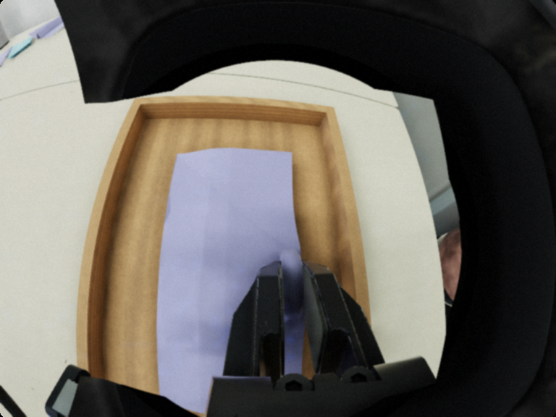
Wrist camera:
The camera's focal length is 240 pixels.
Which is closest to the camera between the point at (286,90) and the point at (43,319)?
point at (43,319)

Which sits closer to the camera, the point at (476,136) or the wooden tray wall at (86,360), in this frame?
point at (476,136)

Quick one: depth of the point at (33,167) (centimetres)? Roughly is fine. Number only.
14

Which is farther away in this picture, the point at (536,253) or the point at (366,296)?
point at (366,296)

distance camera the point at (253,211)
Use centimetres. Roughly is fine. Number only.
13

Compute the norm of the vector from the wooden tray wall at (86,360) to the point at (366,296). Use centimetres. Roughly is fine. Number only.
16

